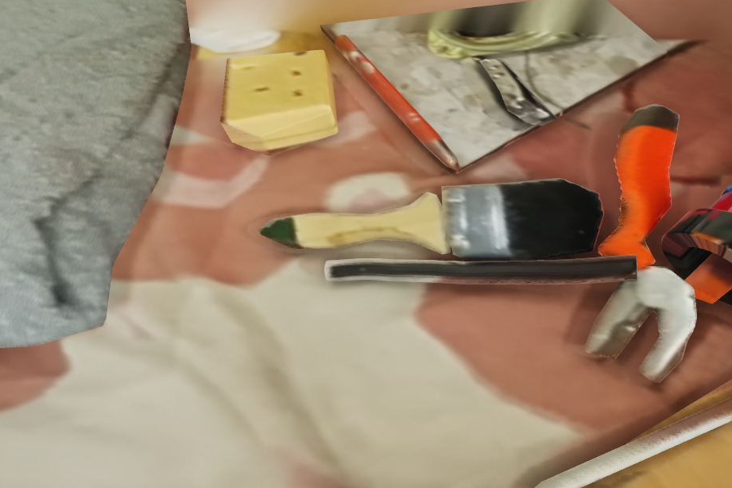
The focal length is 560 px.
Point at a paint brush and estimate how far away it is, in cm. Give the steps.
Position in the image: (497, 234)
Endpoints: (269, 238), (604, 215)
Apparent span = √((604 − 269)² + (238 − 215)²) = 336 px
True span ≈ 18.2 cm
Depth = focal length × true span ÷ apparent span = 560 × 18.2 ÷ 336 = 30.3 cm
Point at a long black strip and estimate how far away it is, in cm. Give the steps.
Position in the image: (384, 269)
Endpoints: (325, 273), (636, 268)
Apparent span = √((636 − 325)² + (273 − 268)²) = 311 px
True span ≈ 15.4 cm
Depth = focal length × true span ÷ apparent span = 560 × 15.4 ÷ 311 = 27.7 cm
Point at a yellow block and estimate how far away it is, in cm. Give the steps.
Position in the image: (286, 110)
Endpoints: (220, 109), (334, 99)
Apparent span = √((334 − 220)² + (109 − 99)²) = 114 px
True span ≈ 8.1 cm
Depth = focal length × true span ÷ apparent span = 560 × 8.1 ÷ 114 = 39.8 cm
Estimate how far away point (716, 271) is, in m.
0.248
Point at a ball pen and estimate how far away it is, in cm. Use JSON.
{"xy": [377, 79], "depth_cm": 36.9}
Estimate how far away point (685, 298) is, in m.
0.242
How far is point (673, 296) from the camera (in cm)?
24.5
